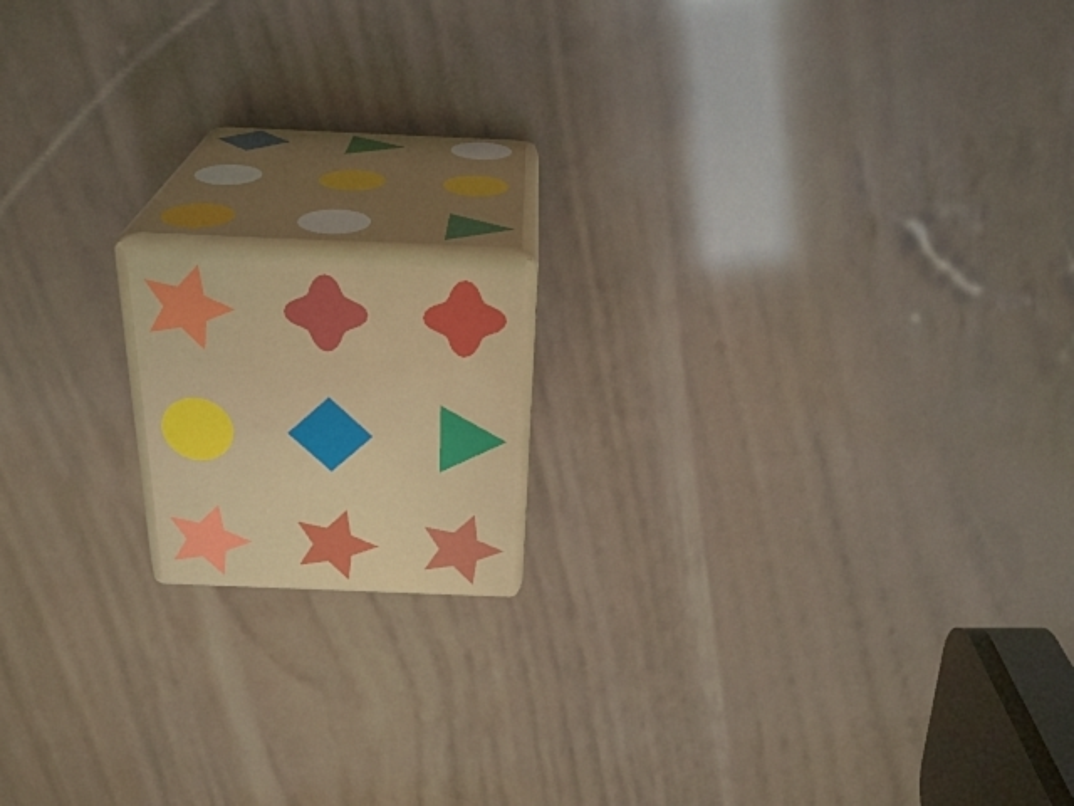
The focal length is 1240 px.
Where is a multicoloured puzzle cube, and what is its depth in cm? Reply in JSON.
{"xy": [276, 267], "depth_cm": 16.7}
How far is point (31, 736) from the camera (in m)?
0.281
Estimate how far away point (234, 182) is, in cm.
18.7
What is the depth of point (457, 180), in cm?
19.3
